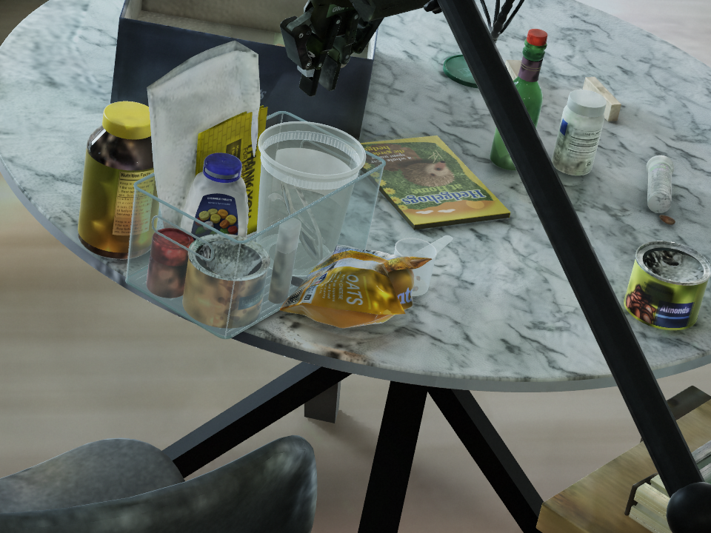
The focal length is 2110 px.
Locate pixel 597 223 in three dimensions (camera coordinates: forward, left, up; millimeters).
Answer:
(2495, -286, 50)

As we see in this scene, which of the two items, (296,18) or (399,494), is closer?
(296,18)

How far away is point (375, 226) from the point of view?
2.41 meters

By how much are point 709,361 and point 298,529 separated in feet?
1.71

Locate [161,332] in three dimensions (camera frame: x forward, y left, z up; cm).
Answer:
(347.3, 31.9, -10.9)

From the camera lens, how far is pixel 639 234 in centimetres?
249.1

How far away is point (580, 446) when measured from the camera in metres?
3.39

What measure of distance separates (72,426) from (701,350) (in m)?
1.24

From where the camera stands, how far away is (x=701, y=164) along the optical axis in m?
2.66

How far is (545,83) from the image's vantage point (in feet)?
9.15

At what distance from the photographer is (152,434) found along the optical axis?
3.24m

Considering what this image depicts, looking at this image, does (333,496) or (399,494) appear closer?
(399,494)

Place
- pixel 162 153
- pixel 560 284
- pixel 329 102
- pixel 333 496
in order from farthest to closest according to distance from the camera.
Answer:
pixel 333 496, pixel 329 102, pixel 560 284, pixel 162 153

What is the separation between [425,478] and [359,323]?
1.09 metres

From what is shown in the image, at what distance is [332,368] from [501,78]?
542 mm

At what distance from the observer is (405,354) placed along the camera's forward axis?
2199mm

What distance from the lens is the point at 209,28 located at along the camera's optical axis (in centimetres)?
276.2
